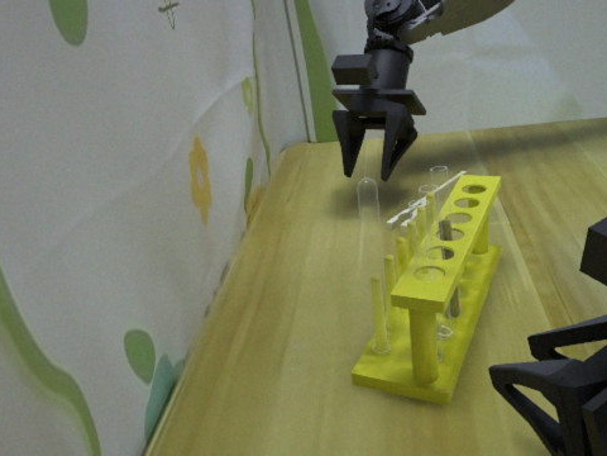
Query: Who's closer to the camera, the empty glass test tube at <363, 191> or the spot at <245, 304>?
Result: The nearer one is the empty glass test tube at <363, 191>.
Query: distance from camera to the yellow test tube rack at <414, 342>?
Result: The camera is 43.8 cm from the yellow test tube rack at <414, 342>.
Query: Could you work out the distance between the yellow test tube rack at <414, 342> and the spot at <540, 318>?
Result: About 15.2 cm.
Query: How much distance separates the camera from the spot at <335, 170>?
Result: It's roughly 91.3 cm from the lens.
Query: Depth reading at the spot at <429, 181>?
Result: About 82.7 cm from the camera.
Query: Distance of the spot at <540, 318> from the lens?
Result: It's 52.2 cm away.
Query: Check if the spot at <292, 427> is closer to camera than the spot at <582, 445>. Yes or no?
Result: no
